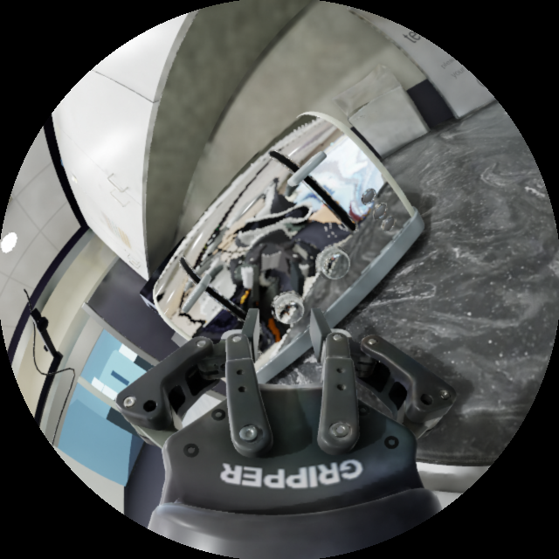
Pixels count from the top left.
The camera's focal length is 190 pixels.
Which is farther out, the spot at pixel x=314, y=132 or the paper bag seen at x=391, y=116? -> The paper bag seen at x=391, y=116, it's more distant.
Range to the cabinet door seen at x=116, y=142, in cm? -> Maybe 31.1cm.
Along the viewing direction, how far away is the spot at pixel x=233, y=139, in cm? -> That's 54.2cm.
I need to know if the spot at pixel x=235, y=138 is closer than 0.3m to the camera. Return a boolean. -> False
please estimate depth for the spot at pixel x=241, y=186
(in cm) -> Looks like 14.4cm.
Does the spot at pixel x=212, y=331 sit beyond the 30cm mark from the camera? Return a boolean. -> False
